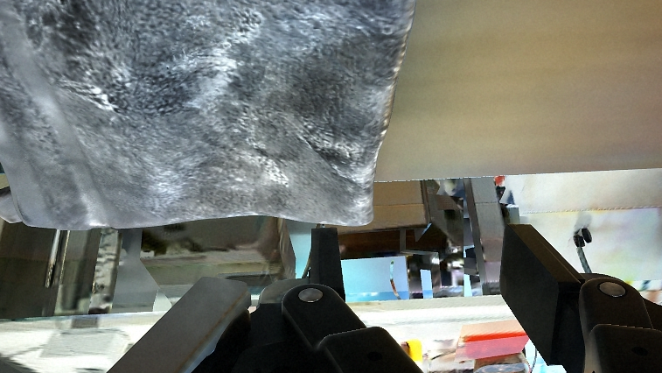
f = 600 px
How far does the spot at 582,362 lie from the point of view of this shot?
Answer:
12.7 cm
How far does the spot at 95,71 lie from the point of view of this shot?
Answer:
20.6 cm
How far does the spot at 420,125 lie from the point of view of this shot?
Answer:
27.8 cm
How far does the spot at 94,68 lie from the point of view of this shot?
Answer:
20.5 cm
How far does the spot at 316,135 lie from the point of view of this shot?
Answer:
24.1 cm
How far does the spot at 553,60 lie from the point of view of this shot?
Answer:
24.2 cm
